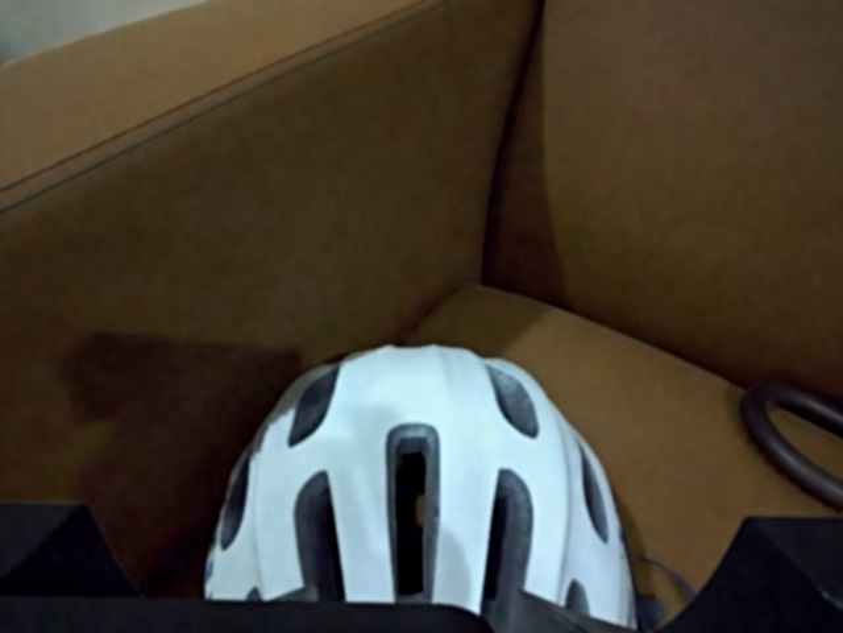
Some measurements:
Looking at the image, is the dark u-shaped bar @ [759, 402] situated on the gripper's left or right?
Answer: Right
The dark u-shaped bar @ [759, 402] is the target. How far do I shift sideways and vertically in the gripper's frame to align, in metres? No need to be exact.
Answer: Right 0.26 m, down 0.06 m
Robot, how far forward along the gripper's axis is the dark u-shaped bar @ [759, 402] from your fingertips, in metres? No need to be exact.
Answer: Approximately 0.21 m
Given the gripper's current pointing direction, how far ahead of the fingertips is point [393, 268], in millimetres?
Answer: Approximately 254 mm
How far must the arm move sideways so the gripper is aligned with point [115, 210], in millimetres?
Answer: Left 103 mm
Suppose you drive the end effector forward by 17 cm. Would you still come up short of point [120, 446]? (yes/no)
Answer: No
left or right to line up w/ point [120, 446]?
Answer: Left
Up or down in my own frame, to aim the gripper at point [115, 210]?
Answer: Up
